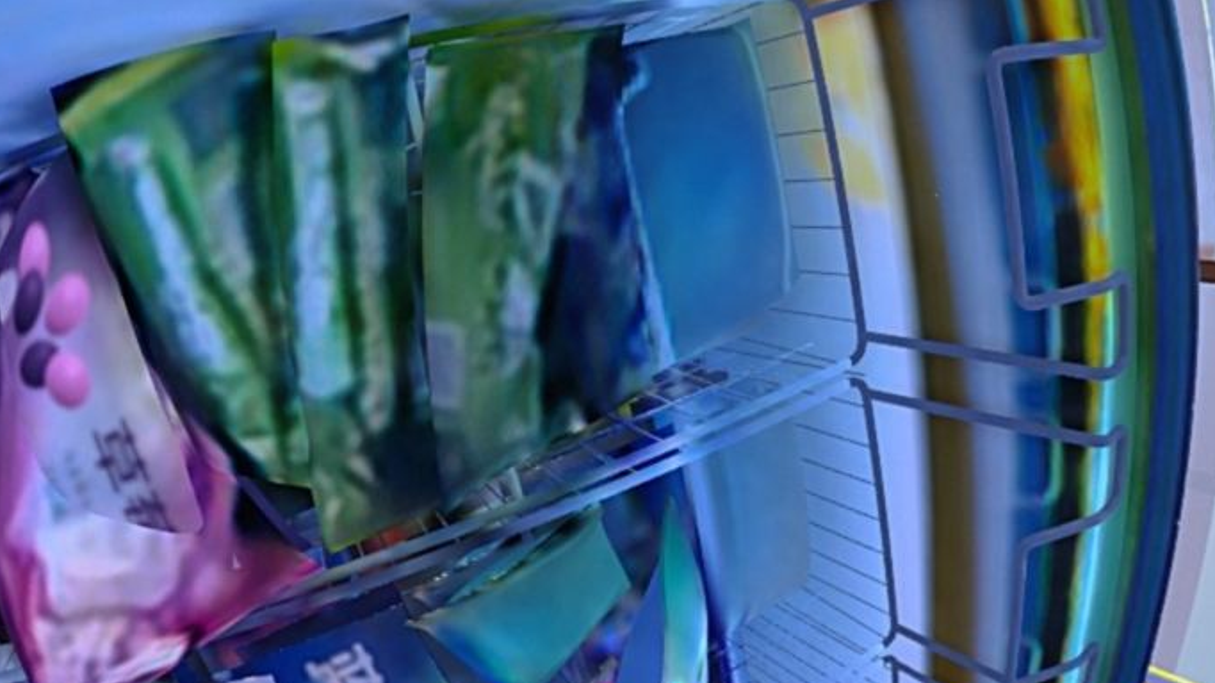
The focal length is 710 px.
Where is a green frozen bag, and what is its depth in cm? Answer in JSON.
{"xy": [522, 293], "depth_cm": 25.4}
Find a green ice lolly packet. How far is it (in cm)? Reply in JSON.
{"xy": [335, 352], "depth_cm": 22.5}
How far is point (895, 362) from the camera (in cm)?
33.8
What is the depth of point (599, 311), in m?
0.273
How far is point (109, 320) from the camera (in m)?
0.183
